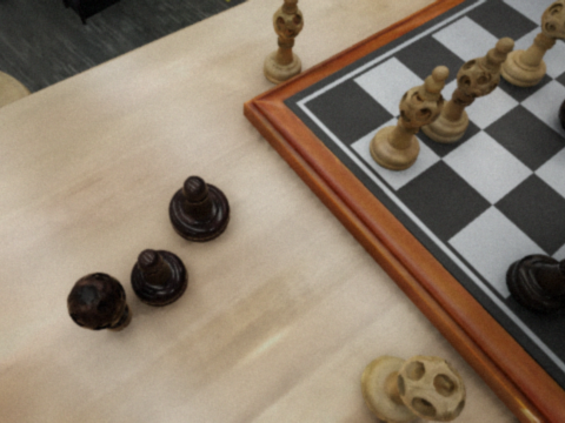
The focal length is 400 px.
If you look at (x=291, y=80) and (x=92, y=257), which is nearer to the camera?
(x=92, y=257)

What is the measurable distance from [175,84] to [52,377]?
204mm

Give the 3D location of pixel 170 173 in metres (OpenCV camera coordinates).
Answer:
(-0.073, -0.025, 0.250)

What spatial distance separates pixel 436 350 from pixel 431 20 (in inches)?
9.49

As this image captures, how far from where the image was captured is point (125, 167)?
248 mm

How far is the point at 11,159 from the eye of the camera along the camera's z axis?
0.24 meters

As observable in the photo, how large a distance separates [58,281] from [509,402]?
243mm

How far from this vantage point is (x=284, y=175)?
0.26 m

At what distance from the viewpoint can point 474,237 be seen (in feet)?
0.76

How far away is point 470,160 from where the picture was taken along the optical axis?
10.03 inches

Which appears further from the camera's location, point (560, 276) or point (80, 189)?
point (80, 189)

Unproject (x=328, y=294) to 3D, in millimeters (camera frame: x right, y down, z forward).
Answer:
(26, 47, 226)

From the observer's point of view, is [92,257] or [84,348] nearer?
[84,348]

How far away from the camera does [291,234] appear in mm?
240

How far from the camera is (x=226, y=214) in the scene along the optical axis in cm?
23.0

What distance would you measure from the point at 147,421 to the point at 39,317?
80mm

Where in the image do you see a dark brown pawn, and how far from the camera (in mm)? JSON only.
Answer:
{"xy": [195, 210], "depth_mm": 219}

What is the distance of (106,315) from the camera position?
171 millimetres
